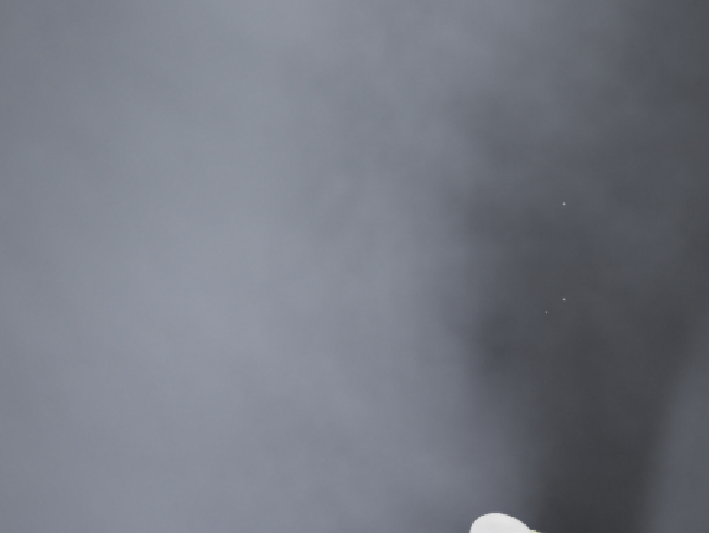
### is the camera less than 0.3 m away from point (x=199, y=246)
yep

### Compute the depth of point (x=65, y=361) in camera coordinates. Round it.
around 19 cm

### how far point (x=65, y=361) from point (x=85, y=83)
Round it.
around 8 cm

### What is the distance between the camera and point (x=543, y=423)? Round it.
around 16 cm

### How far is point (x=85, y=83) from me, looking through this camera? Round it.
around 19 cm

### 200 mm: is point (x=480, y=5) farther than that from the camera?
nope

